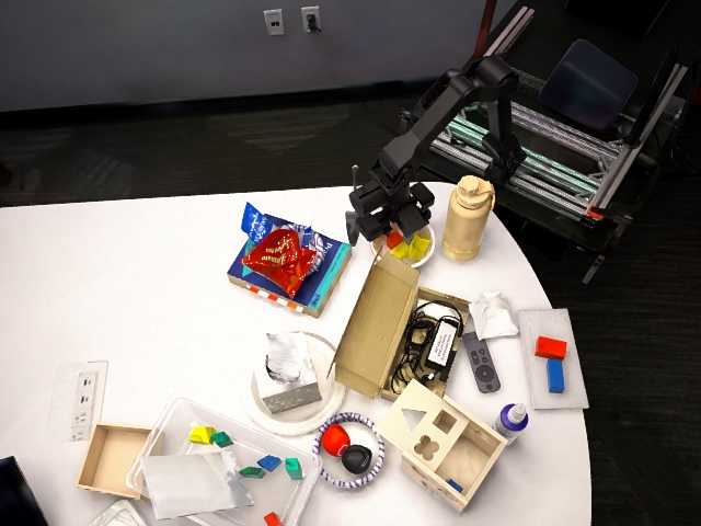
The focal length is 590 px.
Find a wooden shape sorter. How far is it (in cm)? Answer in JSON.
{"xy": [454, 454], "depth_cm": 119.8}
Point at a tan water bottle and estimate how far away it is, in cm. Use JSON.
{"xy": [467, 241], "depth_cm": 133.5}
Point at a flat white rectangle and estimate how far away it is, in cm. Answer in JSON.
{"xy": [186, 477], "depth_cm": 109.1}
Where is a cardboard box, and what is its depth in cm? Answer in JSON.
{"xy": [375, 328], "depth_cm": 126.7}
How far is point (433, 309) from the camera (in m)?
1.351
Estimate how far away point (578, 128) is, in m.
1.596
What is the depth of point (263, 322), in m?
1.368
